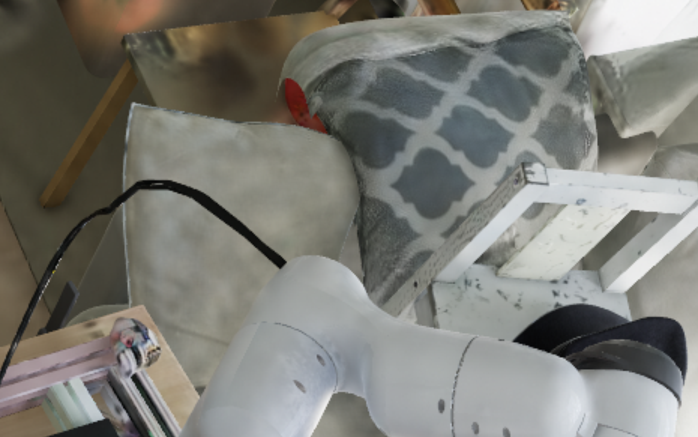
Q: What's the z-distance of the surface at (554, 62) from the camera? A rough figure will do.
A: The camera is separated from the surface at (554, 62) by 4.5m.
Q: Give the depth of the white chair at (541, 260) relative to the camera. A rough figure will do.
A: The estimated depth of the white chair at (541, 260) from the camera is 4.1m.
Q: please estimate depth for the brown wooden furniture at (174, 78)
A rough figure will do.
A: The brown wooden furniture at (174, 78) lies at roughly 4.7m from the camera.
